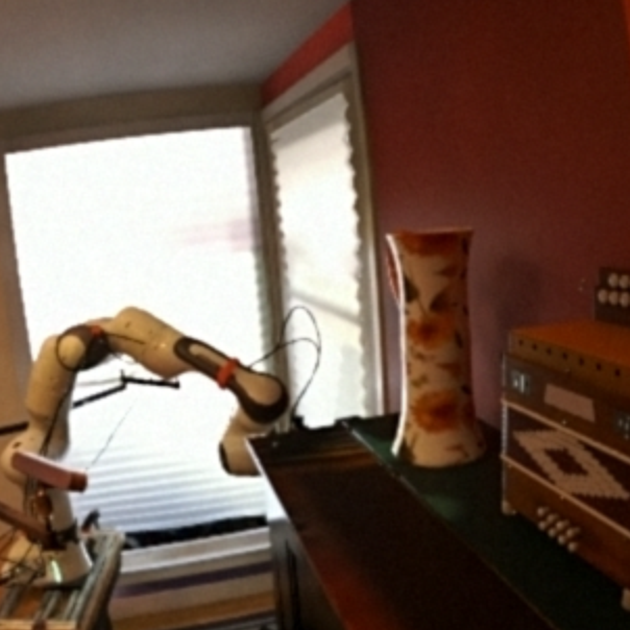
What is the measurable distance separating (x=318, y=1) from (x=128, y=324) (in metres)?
0.89

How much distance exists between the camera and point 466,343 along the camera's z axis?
0.91m

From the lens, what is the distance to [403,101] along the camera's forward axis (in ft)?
4.22

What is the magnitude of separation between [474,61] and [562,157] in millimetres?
272

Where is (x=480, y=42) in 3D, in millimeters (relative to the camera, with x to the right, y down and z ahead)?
(276, -444, 974)

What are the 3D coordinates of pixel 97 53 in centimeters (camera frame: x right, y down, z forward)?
(-59.1, -74.4, 164.0)

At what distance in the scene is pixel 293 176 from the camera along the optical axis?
214.4cm

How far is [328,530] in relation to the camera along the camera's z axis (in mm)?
745

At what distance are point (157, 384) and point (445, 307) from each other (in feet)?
4.37

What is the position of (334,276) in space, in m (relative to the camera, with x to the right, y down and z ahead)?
(0.058, -0.112, 1.882)

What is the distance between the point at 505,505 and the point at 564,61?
0.58 m

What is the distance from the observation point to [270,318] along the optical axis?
104.09 inches

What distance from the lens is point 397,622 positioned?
1.818 feet

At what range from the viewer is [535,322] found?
37.72 inches

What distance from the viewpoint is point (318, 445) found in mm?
1032

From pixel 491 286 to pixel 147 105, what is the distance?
68.44 inches

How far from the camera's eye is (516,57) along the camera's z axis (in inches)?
35.11
